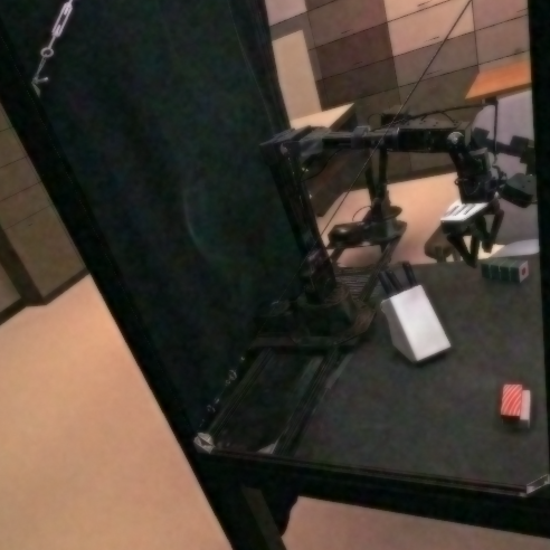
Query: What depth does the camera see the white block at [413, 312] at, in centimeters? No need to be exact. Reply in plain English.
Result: The white block at [413, 312] sits about 101 centimeters away.
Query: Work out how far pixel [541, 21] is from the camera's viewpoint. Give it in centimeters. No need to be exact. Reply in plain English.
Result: Approximately 44 centimeters.
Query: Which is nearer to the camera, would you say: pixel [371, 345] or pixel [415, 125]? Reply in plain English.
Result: That would be pixel [415, 125].
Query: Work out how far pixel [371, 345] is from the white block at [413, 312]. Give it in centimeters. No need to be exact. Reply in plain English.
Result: Looks like 15 centimeters.
